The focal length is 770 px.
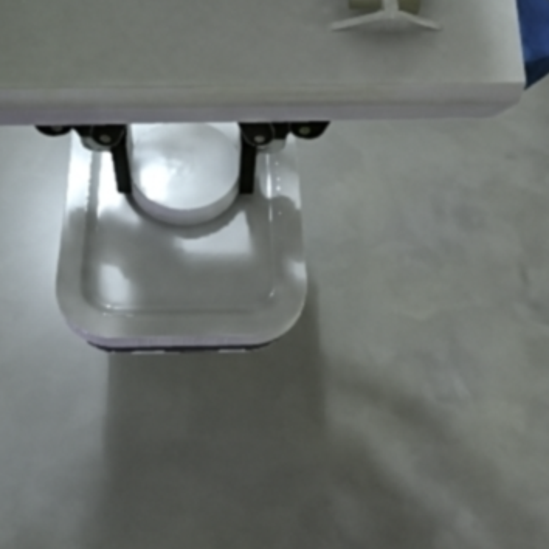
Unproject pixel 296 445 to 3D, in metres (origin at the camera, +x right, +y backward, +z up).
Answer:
(0.012, -0.404, -0.088)

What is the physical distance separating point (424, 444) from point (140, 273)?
18.1 cm

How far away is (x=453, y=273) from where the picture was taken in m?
0.461

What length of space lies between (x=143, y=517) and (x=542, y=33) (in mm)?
299

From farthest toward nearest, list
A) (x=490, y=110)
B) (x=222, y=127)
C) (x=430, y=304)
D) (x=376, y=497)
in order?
(x=430, y=304) → (x=376, y=497) → (x=222, y=127) → (x=490, y=110)

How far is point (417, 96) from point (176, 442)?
280 millimetres

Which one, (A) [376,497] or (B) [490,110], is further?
(A) [376,497]

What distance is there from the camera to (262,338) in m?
0.322

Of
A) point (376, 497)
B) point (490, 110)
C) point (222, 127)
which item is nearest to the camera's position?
point (490, 110)

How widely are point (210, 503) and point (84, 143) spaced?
0.186 meters

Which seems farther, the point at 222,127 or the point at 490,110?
the point at 222,127

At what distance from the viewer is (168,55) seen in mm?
154

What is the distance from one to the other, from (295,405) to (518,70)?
11.03 inches

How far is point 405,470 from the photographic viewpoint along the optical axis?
403mm

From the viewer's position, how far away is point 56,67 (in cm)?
15.1

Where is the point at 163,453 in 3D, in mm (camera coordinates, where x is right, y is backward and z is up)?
(-56, -396, -89)

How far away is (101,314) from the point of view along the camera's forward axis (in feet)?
1.038

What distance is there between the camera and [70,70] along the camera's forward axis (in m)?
0.151

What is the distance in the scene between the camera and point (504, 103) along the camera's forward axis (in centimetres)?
16.4

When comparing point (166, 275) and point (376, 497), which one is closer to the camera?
point (166, 275)

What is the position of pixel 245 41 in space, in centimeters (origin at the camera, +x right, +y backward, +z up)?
(-0.6, -15.6, 4.8)

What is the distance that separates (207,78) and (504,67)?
6.3cm

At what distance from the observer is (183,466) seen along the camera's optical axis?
39.4 centimetres
